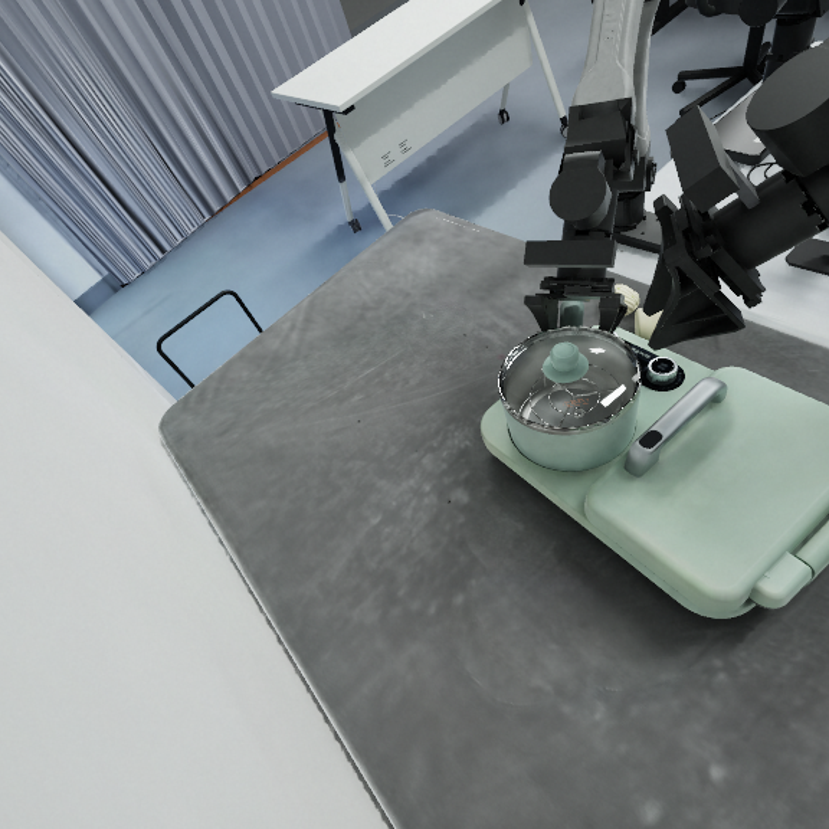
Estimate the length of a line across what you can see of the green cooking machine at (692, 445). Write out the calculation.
Real size ≈ 26.0 cm
Edge pixels: (611, 548), (752, 371)
Size in the image = √((752 - 611)² + (548 - 371)²) = 226 px
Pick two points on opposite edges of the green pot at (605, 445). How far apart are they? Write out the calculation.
Real size ≈ 13.9 cm
Edge pixels: (511, 434), (634, 428)
Size in the image = √((634 - 511)² + (434 - 428)²) = 123 px
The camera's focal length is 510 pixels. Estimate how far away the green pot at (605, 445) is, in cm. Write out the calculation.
Distance from the camera = focal length · real size / size in the image = 510 · 13.9 / 123 = 57.6 cm
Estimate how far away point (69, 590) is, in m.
0.341
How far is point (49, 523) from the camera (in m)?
0.386
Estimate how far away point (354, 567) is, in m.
0.691
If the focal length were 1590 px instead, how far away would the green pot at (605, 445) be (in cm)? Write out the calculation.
Distance from the camera = focal length · real size / size in the image = 1590 · 13.9 / 123 = 179.7 cm
